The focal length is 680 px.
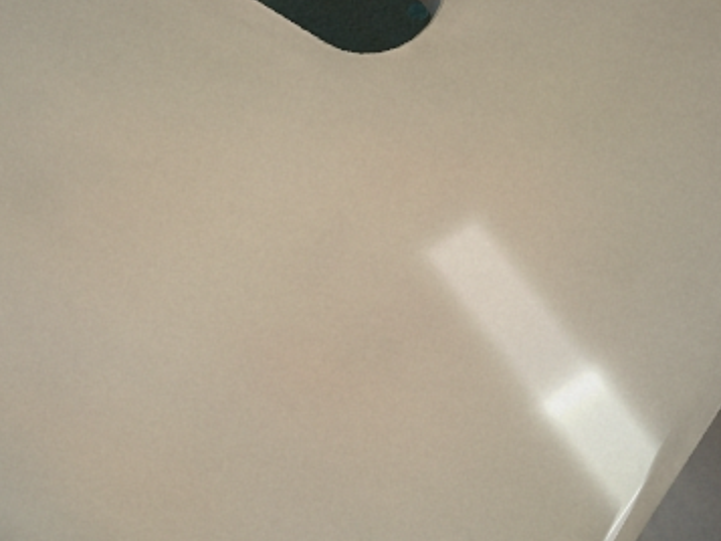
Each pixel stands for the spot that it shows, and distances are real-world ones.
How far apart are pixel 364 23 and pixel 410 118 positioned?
88 millimetres

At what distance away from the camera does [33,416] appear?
0.066 m

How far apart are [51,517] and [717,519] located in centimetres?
15.7

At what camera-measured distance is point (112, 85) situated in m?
0.075

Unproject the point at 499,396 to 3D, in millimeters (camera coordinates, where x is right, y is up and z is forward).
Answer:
(13, -12, 65)

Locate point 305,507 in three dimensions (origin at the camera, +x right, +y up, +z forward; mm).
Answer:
(-5, -22, 63)

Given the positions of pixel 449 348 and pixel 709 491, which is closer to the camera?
pixel 449 348

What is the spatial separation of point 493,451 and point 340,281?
0.84 inches

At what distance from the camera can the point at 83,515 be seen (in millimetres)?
63

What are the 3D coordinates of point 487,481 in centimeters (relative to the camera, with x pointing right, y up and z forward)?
(1.1, -1.9, 6.3)

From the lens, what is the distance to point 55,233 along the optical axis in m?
0.071

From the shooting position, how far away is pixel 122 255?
7.0 cm

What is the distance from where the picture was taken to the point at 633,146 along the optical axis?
72 mm

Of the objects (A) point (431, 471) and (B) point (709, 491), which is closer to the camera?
(A) point (431, 471)

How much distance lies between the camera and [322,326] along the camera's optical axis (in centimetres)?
6.8

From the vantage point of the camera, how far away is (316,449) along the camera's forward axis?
6.4 centimetres

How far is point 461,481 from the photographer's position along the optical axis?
63mm

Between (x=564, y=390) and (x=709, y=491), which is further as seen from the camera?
(x=709, y=491)

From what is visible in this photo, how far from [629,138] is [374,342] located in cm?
3.3

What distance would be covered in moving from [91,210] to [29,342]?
1.5 cm

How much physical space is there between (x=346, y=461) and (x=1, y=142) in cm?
5.2
